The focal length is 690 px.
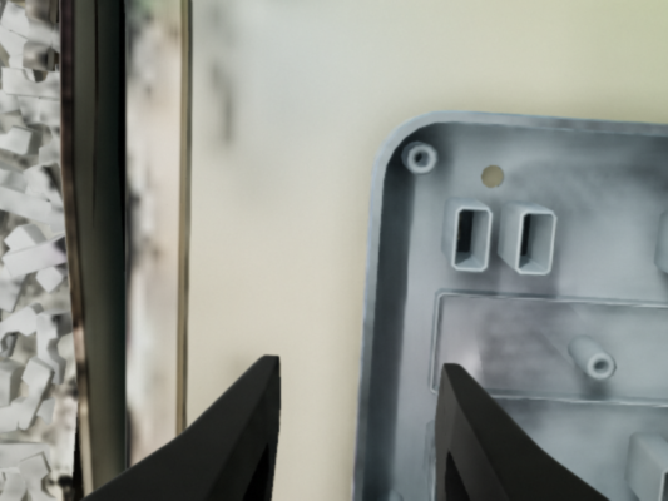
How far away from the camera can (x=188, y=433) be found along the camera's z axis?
0.082 m

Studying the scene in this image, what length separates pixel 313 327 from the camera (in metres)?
0.168

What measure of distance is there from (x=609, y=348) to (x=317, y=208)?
77mm

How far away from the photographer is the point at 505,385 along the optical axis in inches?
6.47

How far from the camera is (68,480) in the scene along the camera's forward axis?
0.545ft

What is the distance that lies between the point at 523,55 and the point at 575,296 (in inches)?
2.24

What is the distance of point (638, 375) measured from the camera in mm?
163

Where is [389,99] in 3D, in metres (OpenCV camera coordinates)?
(0.013, -0.035, 0.158)

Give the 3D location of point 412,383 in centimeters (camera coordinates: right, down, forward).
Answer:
(1.9, 3.2, 16.5)

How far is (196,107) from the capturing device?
0.160 metres

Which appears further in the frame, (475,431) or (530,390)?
(530,390)

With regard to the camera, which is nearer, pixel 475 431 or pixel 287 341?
pixel 475 431

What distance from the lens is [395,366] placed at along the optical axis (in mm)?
165

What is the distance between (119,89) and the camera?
0.184m

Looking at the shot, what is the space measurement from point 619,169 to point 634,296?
0.099 ft

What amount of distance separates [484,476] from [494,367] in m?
0.086

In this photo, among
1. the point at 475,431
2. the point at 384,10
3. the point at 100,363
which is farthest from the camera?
the point at 100,363

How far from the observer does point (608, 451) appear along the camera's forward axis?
0.546 ft

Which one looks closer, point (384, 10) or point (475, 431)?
point (475, 431)

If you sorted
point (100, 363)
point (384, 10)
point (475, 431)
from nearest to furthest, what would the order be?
point (475, 431) → point (384, 10) → point (100, 363)

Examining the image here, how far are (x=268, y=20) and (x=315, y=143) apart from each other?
29 mm

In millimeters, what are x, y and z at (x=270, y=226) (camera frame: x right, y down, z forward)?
(-15, -6, 164)

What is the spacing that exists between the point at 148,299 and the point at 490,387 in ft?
0.275
